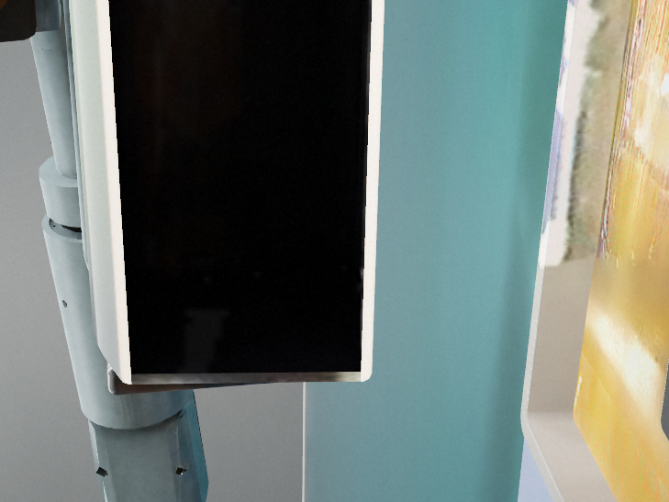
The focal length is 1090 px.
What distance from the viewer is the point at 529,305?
19.63 inches

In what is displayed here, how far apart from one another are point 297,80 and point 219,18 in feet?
0.045

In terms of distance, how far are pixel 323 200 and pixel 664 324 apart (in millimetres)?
195

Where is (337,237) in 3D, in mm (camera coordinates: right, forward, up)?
(0, 156, 2)

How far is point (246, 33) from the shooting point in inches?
5.60

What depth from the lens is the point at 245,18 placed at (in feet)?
0.464

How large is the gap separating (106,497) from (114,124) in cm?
44.4

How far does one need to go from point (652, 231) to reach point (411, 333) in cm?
52.6

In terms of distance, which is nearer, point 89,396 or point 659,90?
point 659,90

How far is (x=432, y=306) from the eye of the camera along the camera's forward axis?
75.1 centimetres

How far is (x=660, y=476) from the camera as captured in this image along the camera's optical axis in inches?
12.76

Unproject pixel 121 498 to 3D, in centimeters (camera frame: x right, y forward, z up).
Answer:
(-10.3, 52.5, -12.0)

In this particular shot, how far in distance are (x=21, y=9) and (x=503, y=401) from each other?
15.40 inches

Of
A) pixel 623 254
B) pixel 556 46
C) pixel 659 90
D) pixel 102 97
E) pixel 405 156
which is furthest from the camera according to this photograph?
pixel 405 156

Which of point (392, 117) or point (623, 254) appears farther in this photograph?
point (392, 117)

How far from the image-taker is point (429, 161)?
75.7cm

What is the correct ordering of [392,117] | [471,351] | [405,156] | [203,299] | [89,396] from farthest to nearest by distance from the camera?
1. [392,117]
2. [405,156]
3. [471,351]
4. [89,396]
5. [203,299]

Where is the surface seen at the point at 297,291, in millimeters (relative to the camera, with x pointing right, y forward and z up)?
(-5, 149, -6)

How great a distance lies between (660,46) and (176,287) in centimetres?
21.8

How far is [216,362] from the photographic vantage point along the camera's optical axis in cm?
12.8

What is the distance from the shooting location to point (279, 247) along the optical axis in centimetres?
15.5

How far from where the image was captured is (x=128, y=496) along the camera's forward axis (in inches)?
20.64
